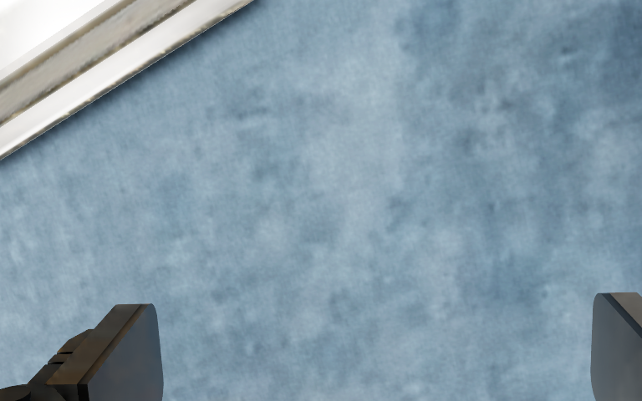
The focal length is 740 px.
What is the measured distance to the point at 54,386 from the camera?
0.365 ft

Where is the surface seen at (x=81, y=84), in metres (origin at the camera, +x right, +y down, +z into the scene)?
(-0.077, -0.037, 0.238)

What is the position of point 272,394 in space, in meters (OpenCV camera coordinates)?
(-0.018, 0.070, 0.267)

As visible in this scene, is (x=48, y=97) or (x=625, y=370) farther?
(x=48, y=97)

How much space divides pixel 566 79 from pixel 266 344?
13.3 centimetres

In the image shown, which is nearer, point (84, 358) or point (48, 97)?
point (84, 358)

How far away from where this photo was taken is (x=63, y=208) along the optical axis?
26.7 cm

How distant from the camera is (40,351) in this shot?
28.3cm

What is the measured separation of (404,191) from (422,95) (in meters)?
0.031

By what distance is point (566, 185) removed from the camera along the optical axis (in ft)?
0.752

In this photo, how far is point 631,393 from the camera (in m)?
0.123

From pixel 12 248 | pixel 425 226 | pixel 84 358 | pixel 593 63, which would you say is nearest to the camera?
pixel 84 358

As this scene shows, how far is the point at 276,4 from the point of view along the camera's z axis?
0.768ft

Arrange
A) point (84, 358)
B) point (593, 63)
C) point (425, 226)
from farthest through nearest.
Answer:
point (425, 226), point (593, 63), point (84, 358)

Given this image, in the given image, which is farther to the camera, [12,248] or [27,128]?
[12,248]

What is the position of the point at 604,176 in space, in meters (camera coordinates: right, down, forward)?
(0.086, -0.007, 0.226)

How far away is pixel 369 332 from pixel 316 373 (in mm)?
25

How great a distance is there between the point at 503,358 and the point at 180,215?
119 millimetres

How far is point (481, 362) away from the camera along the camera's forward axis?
24.8cm

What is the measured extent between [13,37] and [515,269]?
0.185m

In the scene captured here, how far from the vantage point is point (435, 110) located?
23.2 centimetres

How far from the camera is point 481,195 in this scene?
235 millimetres

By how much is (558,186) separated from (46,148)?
17.4 cm
